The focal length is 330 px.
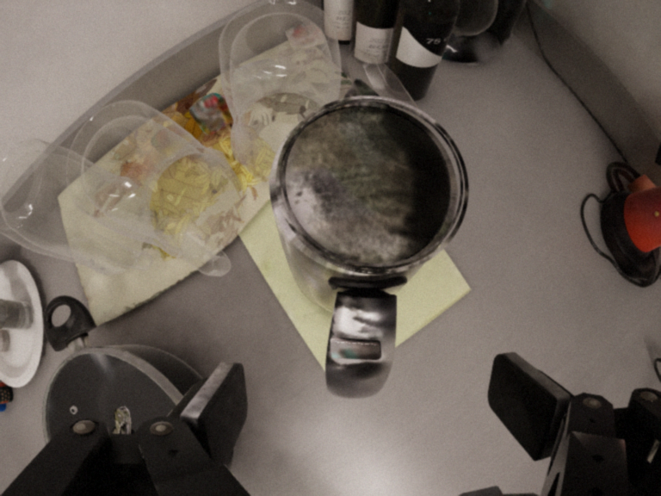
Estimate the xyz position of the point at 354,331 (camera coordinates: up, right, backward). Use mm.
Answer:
(-47, 13, -182)

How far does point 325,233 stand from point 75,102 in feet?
1.419

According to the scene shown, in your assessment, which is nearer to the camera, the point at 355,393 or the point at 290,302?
the point at 355,393

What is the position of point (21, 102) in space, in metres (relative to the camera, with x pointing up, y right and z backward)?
(0.188, -0.397, -0.264)

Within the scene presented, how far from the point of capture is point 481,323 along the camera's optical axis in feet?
1.291

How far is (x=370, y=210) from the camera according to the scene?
0.593 ft

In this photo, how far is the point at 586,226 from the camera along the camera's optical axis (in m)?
0.419

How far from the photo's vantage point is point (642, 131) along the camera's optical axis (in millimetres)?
375

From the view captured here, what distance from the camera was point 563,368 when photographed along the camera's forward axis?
376 mm

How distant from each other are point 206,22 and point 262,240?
332mm

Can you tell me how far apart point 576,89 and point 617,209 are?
257mm

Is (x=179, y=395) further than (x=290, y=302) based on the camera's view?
No

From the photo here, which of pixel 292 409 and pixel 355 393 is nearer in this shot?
pixel 355 393

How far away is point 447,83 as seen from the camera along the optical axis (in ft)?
1.543

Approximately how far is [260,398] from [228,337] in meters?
0.087

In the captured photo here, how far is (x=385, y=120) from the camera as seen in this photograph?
0.638ft

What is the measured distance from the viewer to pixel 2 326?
1.063 feet
